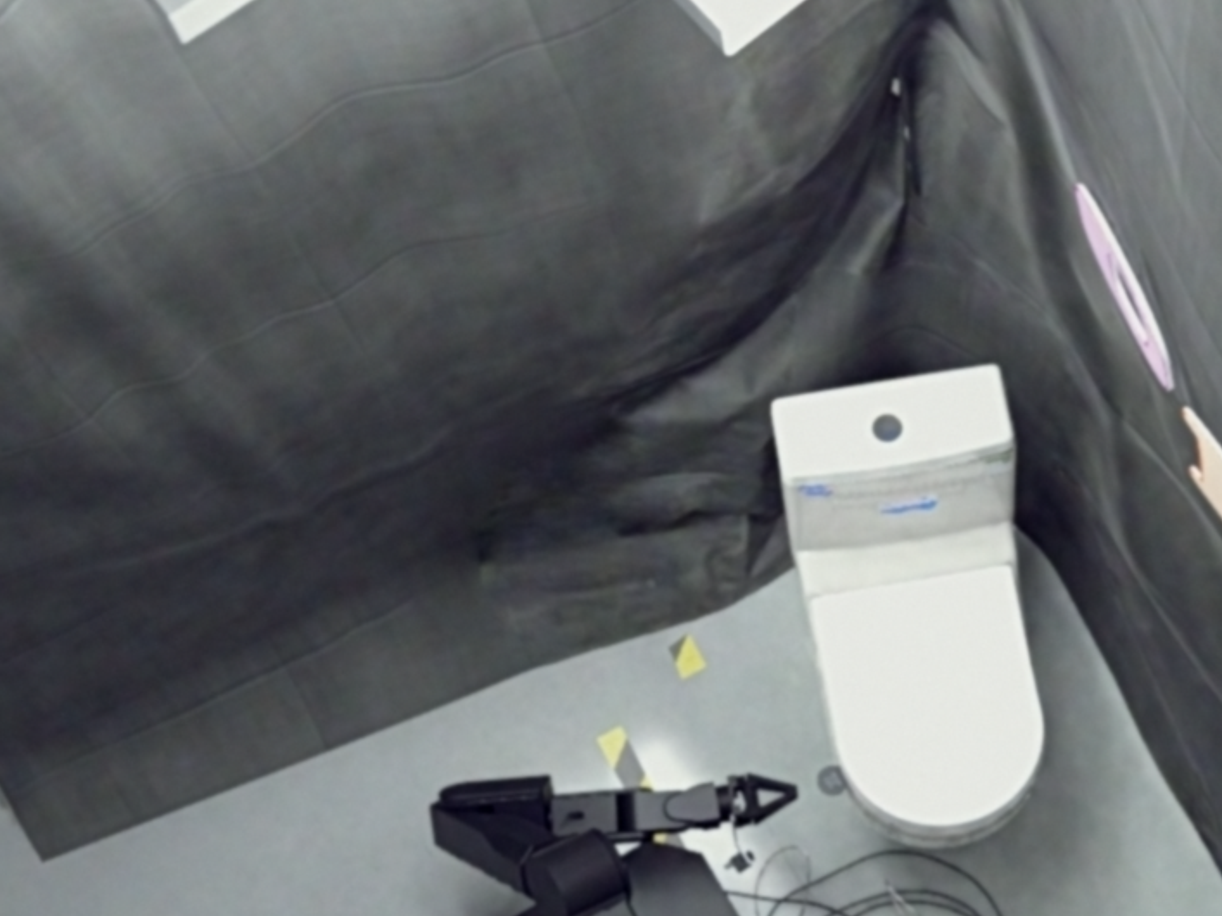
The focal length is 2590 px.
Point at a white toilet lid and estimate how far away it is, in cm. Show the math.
Location: (913, 733)
Edges: (902, 584), (944, 832)
Apparent size = sqrt((944 - 902)^2 + (832 - 584)^2) = 252 px
Actual size ≈ 39.5 cm
Depth = focal length * actual size / apparent size = 2590 * 39.5 / 252 = 406.0 cm
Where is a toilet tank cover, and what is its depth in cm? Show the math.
Location: (948, 405)
Edges: (777, 447), (1007, 408)
Apparent size = sqrt((1007 - 777)^2 + (447 - 408)^2) = 233 px
Actual size ≈ 34.0 cm
Depth = focal length * actual size / apparent size = 2590 * 34.0 / 233 = 377.9 cm
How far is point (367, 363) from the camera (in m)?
3.52
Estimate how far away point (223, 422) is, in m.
3.48
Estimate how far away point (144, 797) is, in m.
4.34
